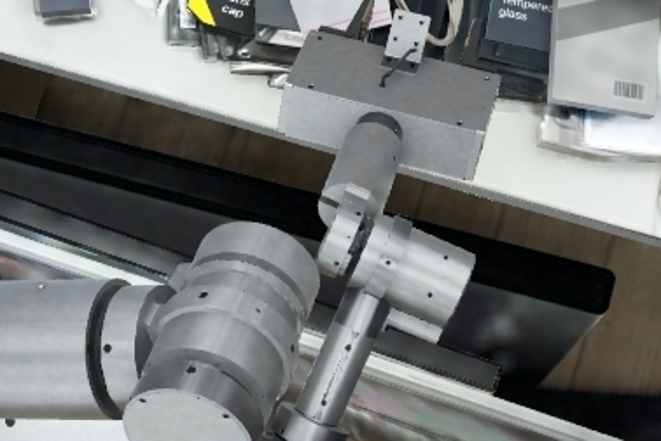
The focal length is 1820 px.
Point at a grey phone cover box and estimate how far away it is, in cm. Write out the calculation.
Location: (597, 27)
Edge pixels: (552, 11), (658, 17)
Size in pixels = √((658 - 552)² + (17 - 11)²) = 106 px
Real size ≈ 10.5 cm
Distance from the camera = focal length × real size / size in pixels = 1820 × 10.5 / 106 = 180.3 cm
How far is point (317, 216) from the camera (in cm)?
206.1
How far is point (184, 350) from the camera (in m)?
0.97
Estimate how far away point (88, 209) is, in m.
2.21
